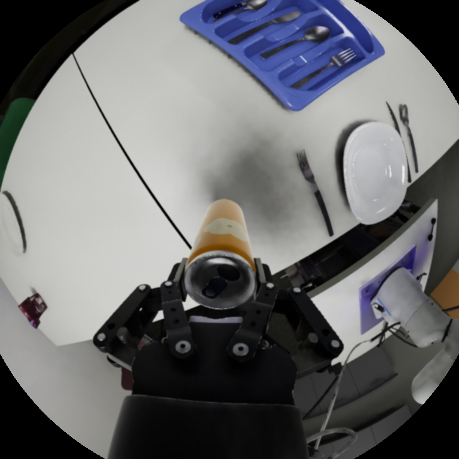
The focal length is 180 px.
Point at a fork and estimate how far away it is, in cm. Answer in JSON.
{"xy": [307, 176], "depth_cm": 30.2}
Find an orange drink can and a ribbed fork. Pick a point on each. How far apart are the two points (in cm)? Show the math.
Orange drink can: at (228, 265), depth ≈ 12.7 cm
Ribbed fork: at (302, 80), depth ≈ 22.7 cm
Gap across the image ≈ 32.1 cm
Depth gap = 22.7 - 12.7 = 10.0 cm
Straight-line distance = √(gap across the image² + depth gap²) = √(32.1² + 10.0²) = 33.6 cm
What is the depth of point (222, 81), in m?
0.24
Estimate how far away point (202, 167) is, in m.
0.30
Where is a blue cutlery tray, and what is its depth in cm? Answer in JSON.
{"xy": [268, 38], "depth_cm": 18.3}
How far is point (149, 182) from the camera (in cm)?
30.3
